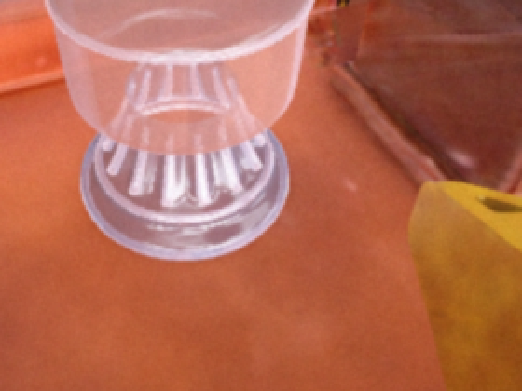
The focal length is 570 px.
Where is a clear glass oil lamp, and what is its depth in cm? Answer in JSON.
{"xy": [209, 95], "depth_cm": 12.9}
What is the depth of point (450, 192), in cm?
9.0
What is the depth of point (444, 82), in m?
0.18
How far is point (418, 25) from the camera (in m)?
0.18
